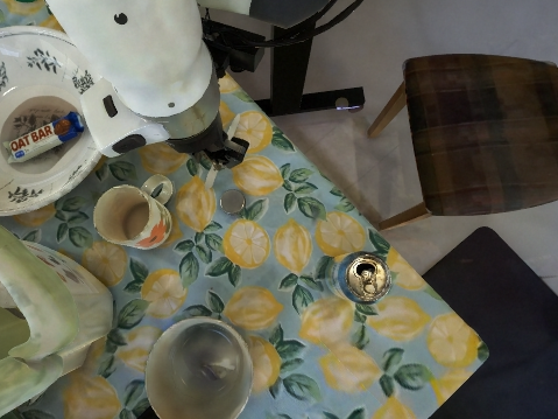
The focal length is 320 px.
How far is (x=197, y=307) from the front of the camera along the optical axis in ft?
1.63

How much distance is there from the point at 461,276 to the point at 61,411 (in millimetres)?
1289

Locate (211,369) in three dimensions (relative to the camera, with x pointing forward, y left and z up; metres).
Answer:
(0.476, 0.103, -0.240)

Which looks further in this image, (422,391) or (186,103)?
(422,391)

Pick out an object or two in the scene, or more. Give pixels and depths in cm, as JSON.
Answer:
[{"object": "mug", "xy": [135, 221], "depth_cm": 51.1}, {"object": "bowl", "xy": [179, 363], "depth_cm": 47.4}, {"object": "soda can", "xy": [361, 285], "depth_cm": 39.8}, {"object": "wrapped snack bar", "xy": [63, 128], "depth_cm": 51.5}, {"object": "wooden chair", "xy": [504, 119], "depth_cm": 90.1}, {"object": "metal jar lid", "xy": [230, 205], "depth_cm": 51.8}]

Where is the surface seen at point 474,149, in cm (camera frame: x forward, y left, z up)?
(88.1, -50.3, 15.4)

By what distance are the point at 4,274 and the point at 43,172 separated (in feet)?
0.94

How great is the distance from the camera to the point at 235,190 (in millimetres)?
523

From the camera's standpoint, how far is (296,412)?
474 mm

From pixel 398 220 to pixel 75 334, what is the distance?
1.02 meters

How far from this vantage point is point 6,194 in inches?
19.39

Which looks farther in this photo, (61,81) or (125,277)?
(61,81)

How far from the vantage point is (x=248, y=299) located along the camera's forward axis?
1.648ft

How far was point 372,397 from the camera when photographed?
48.1 centimetres

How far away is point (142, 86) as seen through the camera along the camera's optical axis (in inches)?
8.53

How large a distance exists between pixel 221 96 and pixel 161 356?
0.43 m

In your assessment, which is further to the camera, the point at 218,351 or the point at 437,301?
the point at 437,301

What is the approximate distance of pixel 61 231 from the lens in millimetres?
513
